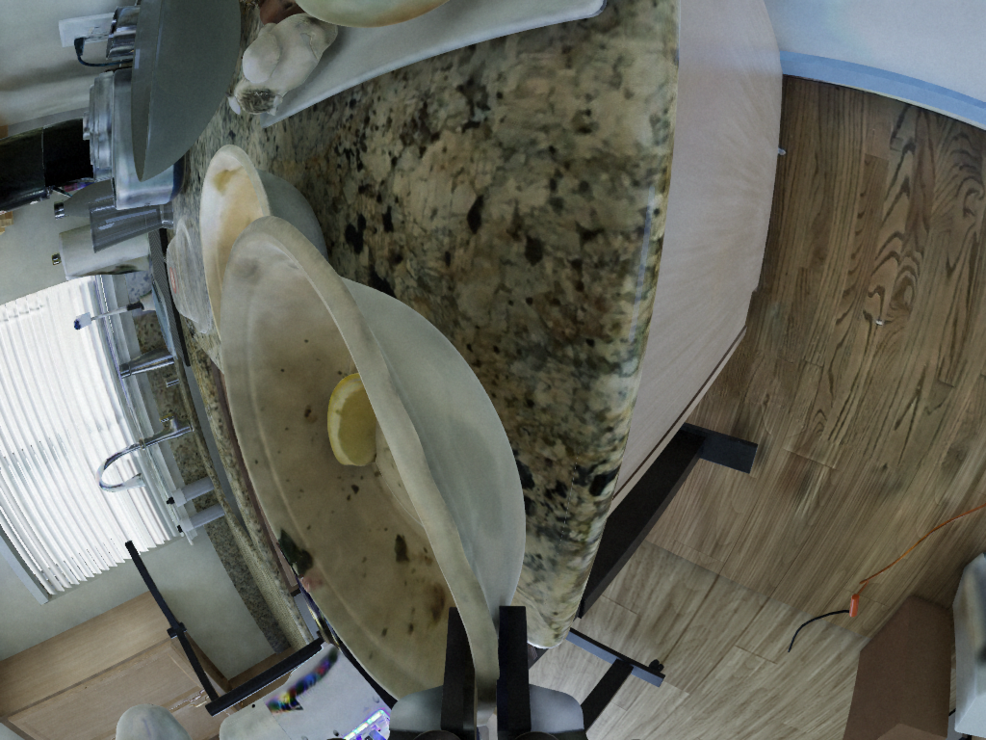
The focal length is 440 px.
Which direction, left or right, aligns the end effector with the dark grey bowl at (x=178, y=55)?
left
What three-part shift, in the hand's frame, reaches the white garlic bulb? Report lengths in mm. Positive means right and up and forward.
(-135, 194, 176)
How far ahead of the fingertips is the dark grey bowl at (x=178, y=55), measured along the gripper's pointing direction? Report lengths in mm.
228
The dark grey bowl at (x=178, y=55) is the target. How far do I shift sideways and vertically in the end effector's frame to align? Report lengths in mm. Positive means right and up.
(-251, 258)
